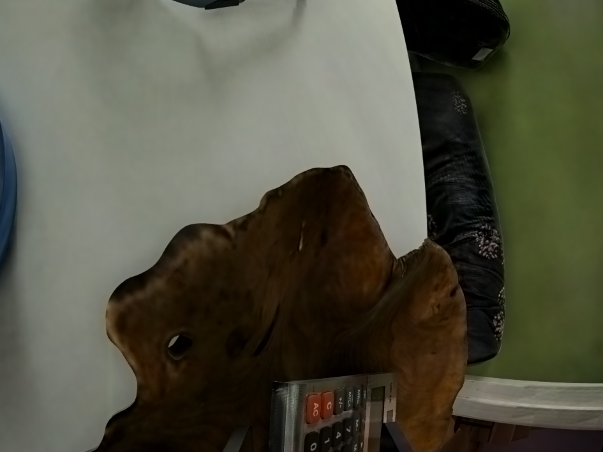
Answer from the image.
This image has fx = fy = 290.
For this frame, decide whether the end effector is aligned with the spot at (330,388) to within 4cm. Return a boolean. true
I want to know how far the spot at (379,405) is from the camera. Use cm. 18.9cm
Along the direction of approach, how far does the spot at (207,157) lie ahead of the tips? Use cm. 1.3cm
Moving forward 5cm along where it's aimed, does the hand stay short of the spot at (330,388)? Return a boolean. false
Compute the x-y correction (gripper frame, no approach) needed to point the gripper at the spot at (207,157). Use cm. 5.6cm left; 13.6cm up
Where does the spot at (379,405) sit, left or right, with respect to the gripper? right
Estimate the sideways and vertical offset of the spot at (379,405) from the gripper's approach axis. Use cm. 5.0cm right; 2.4cm down
